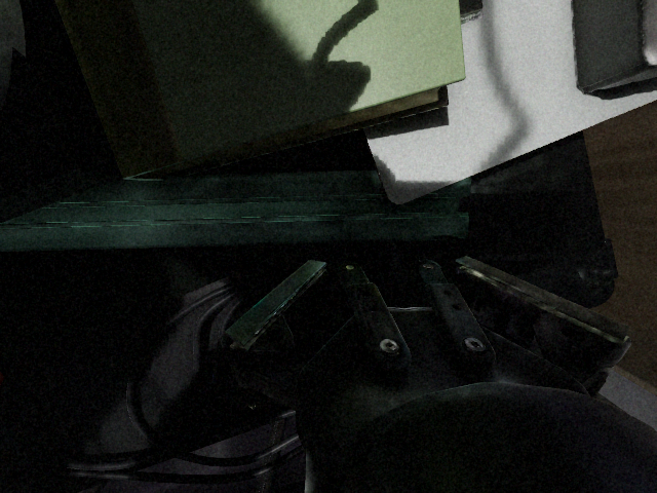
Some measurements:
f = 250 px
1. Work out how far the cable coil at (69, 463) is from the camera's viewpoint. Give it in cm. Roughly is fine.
The camera is 21 cm from the cable coil at (69, 463).
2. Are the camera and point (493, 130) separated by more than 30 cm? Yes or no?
no
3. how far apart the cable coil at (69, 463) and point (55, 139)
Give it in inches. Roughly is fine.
Straight line: 11 in.
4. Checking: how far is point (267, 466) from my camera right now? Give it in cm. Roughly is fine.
Around 21 cm.
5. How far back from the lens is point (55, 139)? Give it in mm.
104 mm from the camera.
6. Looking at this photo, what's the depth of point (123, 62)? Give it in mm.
I'd say 97 mm.
